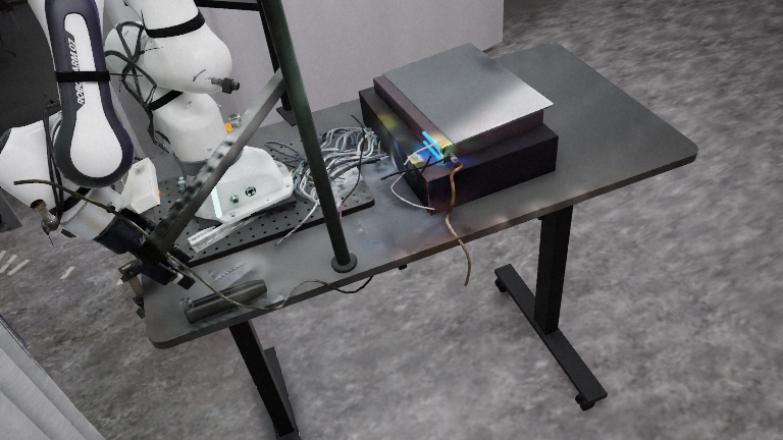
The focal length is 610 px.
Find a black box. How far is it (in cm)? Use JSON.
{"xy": [511, 163], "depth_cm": 125.9}
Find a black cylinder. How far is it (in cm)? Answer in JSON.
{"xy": [201, 310], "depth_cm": 109.8}
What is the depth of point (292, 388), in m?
2.122
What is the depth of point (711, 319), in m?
2.170
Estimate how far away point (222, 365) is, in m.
2.225
